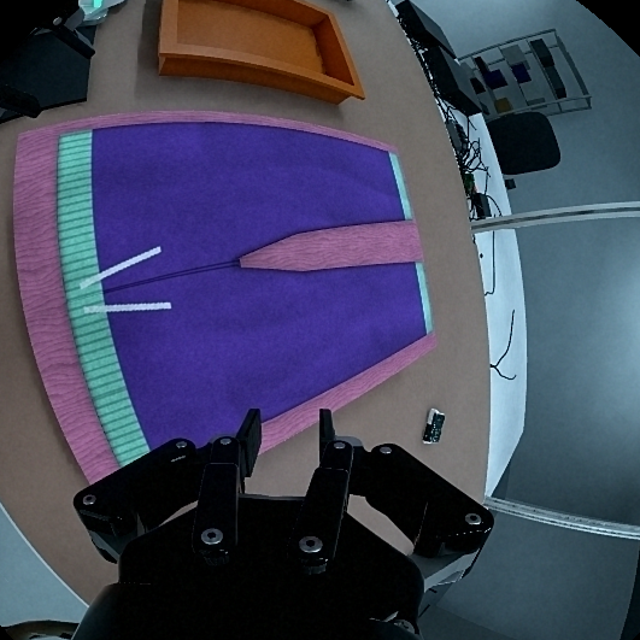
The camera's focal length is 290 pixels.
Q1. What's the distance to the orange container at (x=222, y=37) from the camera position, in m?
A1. 0.309

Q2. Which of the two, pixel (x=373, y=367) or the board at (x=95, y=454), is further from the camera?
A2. pixel (x=373, y=367)

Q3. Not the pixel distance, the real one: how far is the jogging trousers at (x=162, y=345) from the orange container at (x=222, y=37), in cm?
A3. 49.7

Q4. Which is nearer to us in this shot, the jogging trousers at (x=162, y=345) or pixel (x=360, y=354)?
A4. jogging trousers at (x=162, y=345)

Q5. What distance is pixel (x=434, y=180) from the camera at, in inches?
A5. 27.0

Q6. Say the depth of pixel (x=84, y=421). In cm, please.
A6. 17.2

